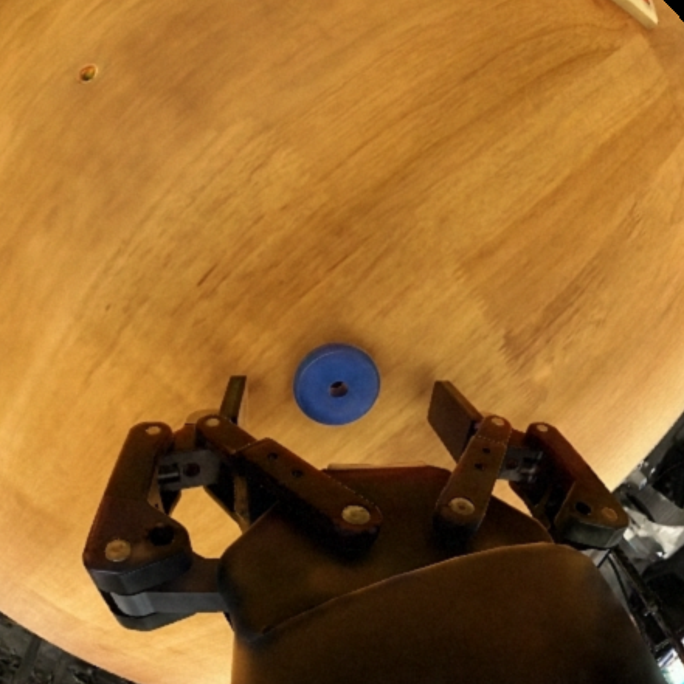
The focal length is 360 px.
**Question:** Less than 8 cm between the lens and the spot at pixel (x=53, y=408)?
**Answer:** No

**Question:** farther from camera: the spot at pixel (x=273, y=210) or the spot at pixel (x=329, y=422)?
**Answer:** The spot at pixel (x=329, y=422)

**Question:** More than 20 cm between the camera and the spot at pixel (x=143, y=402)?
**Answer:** No

